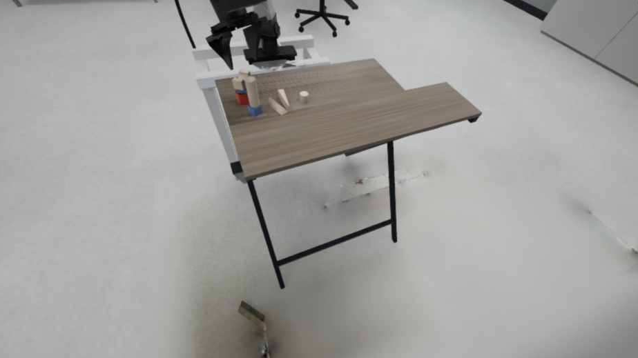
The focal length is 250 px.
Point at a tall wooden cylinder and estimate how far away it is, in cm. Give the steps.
Location: (256, 103)
Endpoints: (249, 75), (255, 107)
Size in pixels = √((255 − 249)² + (107 − 75)²) = 33 px
Actual size ≈ 9.3 cm
Distance = focal length × actual size / size in pixels = 250 × 9.3 / 33 = 70.5 cm
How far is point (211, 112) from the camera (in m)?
1.067
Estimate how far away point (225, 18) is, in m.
0.565
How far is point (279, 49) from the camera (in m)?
1.007
